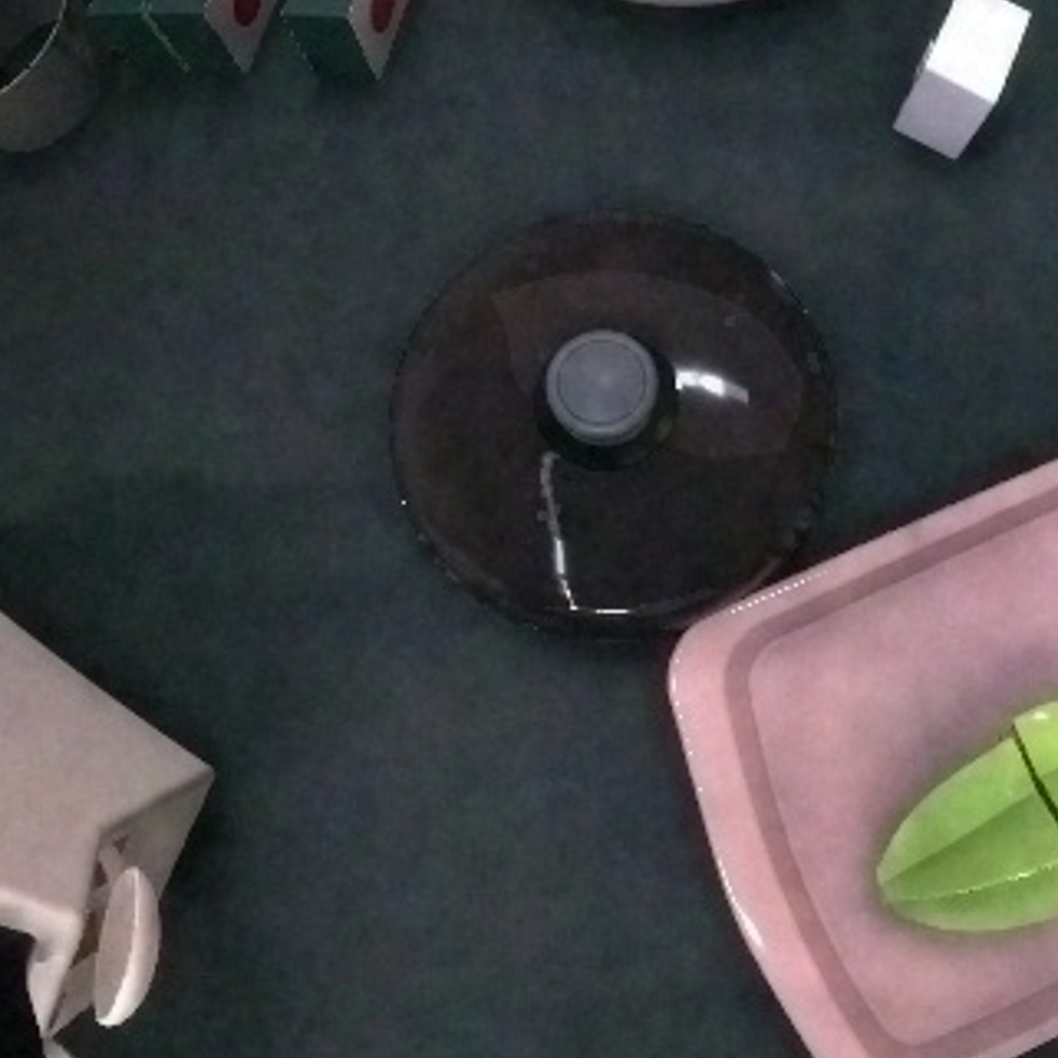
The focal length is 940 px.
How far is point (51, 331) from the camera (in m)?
0.240
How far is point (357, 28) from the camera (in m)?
0.219
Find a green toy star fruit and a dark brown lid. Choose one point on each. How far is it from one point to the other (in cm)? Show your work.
Green toy star fruit: at (1016, 819), depth ~ 20.0 cm
Dark brown lid: at (624, 512), depth ~ 22.2 cm
Gap in the image plane ~ 11.5 cm
Depth gap = 22.2 - 20.0 = 2.2 cm
Total distance = sqrt(gap in the image plane**2 + depth gap**2) = sqrt(11.5**2 + 2.2**2) = 11.7 cm
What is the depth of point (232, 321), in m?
0.241
